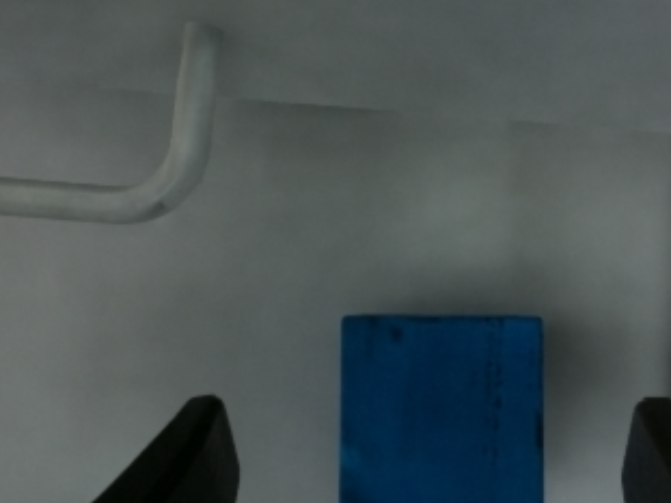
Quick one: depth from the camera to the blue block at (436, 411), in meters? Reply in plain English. The range from the camera to the blue block at (436, 411) is 0.158 meters.
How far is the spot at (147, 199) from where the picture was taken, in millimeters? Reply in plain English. The spot at (147, 199) sits 109 millimeters from the camera.
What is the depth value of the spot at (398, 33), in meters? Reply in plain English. The camera sees the spot at (398, 33) at a depth of 0.104 meters.
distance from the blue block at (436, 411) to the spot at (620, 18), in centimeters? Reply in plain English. The distance separating the blue block at (436, 411) and the spot at (620, 18) is roughly 9.9 centimeters.
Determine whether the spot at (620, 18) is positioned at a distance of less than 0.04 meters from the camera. No
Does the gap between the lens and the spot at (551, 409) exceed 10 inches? No
